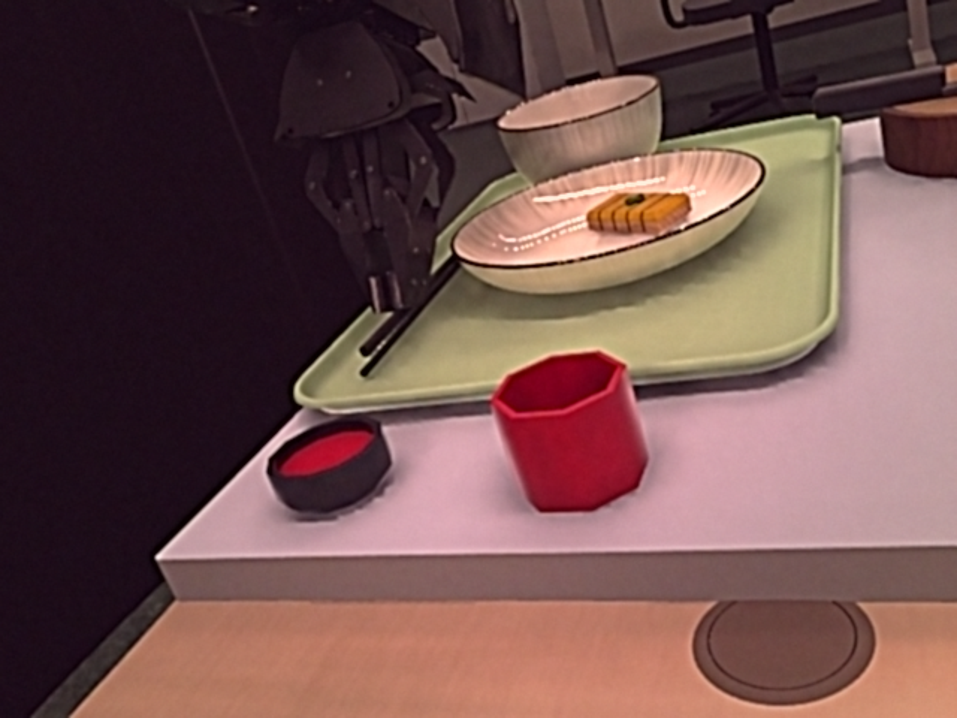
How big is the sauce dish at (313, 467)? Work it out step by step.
Actual size ≈ 5.0 cm
Edge pixels: (272, 486), (389, 446)
Size in pixels = √((389 − 272)² + (486 − 446)²) = 124 px
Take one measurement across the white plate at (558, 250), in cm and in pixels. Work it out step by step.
Actual size ≈ 17.3 cm
Edge pixels: (460, 261), (762, 186)
Size in pixels = √((762 − 460)² + (261 − 186)²) = 311 px
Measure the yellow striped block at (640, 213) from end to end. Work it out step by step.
Actual size ≈ 6.0 cm
Edge pixels: (588, 213), (689, 213)
Size in pixels = 689 − 588 = 101 px
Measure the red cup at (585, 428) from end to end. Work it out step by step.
Actual size ≈ 5.0 cm
Edge pixels: (505, 453), (638, 413)
Size in pixels = √((638 − 505)² + (453 − 413)²) = 139 px
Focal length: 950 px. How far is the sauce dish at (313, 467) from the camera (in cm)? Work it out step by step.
Distance = focal length × actual size ÷ size in pixels = 950 × 5.0 ÷ 124 = 38.3 cm
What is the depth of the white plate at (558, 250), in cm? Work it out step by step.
Distance = focal length × actual size ÷ size in pixels = 950 × 17.3 ÷ 311 = 52.8 cm
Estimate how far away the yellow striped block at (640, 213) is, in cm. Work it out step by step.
Distance = focal length × actual size ÷ size in pixels = 950 × 6.0 ÷ 101 = 56.4 cm
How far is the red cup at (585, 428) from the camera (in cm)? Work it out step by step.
Distance = focal length × actual size ÷ size in pixels = 950 × 5.0 ÷ 139 = 34.2 cm
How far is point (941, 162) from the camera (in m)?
0.522
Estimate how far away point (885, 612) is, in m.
0.279
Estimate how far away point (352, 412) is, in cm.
47.3
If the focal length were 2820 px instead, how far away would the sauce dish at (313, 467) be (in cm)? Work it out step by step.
Distance = focal length × actual size ÷ size in pixels = 2820 × 5.0 ÷ 124 = 113.7 cm
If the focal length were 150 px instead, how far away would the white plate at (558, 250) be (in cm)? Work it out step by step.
Distance = focal length × actual size ÷ size in pixels = 150 × 17.3 ÷ 311 = 8.3 cm
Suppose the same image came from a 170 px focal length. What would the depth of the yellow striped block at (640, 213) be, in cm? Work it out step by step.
Distance = focal length × actual size ÷ size in pixels = 170 × 6.0 ÷ 101 = 10.1 cm
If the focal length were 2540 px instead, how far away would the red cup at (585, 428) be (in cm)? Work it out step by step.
Distance = focal length × actual size ÷ size in pixels = 2540 × 5.0 ÷ 139 = 91.4 cm
